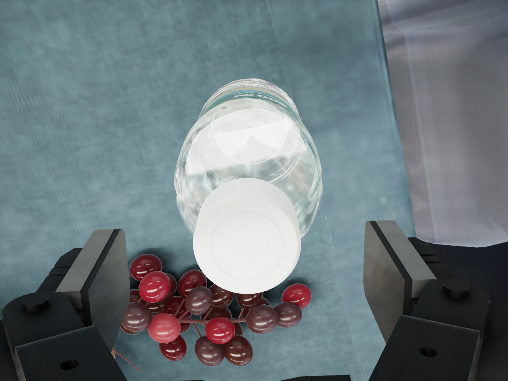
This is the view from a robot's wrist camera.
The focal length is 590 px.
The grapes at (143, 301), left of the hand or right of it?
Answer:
Left!
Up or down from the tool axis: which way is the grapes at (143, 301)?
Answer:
Shift down.
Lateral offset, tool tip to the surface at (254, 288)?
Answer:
Estimate: 0.1 inches right.
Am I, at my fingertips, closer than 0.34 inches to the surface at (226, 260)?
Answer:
No
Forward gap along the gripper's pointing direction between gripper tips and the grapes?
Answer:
The grapes are 8.8 inches ahead.
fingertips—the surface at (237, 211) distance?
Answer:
roughly 0.8 inches
